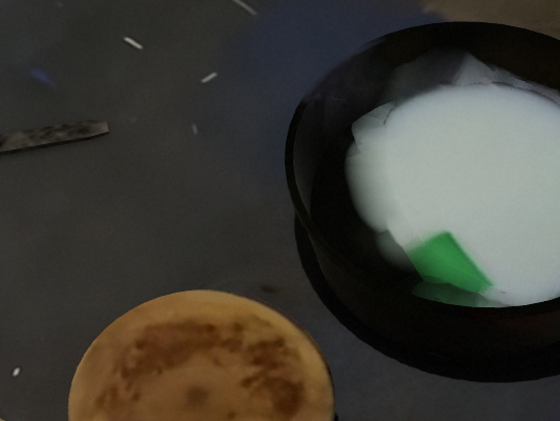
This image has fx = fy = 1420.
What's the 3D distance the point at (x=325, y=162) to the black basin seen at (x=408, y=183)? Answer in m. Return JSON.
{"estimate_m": 0.09}
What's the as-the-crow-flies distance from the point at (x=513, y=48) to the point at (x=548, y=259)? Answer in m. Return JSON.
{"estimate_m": 0.23}
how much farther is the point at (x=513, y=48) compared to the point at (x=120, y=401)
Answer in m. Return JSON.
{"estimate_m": 0.22}
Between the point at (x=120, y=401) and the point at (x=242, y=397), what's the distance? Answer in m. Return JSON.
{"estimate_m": 0.11}
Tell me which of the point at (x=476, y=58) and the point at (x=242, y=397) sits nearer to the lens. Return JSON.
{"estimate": "point at (x=242, y=397)"}
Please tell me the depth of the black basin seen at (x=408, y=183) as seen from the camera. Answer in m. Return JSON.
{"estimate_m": 1.42}
